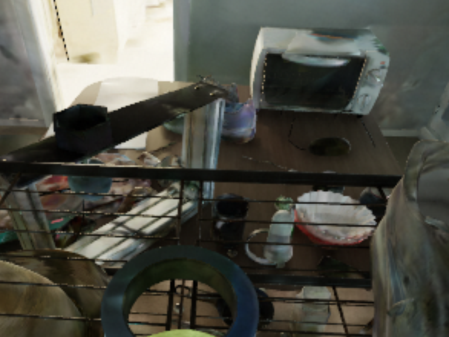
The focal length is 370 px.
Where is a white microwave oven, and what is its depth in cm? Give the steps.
Location: (360, 77)
Opposite edges: (251, 68), (385, 74)
Size in the image = sqrt((385 - 251)^2 + (74 - 68)^2) = 134 px
Physical size: about 37.5 cm
Depth = focal length * physical size / size in the image = 370 * 37.5 / 134 = 103.5 cm
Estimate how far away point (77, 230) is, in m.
0.719
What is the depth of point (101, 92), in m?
1.286
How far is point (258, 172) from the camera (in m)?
0.400
